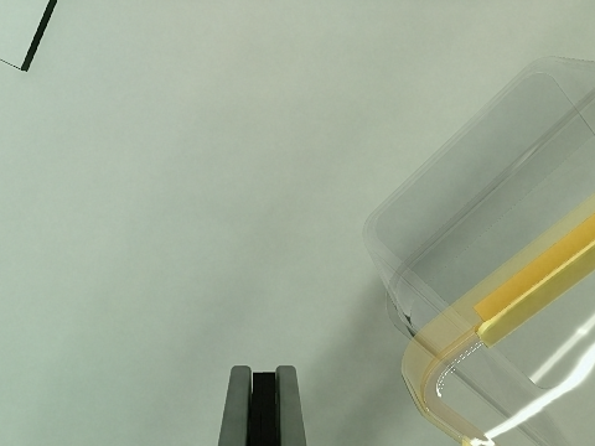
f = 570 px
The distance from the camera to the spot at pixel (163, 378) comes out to 28.5 centimetres.
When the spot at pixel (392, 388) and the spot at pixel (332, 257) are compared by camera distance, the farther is the spot at pixel (392, 388).
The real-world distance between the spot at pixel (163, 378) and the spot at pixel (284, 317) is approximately 6.9 centimetres.
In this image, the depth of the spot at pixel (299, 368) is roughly 30.0 centimetres.
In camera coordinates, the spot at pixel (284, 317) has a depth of 28.4 centimetres.
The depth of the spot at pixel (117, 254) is 25.2 centimetres.
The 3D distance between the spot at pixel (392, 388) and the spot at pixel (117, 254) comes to 16.8 centimetres.
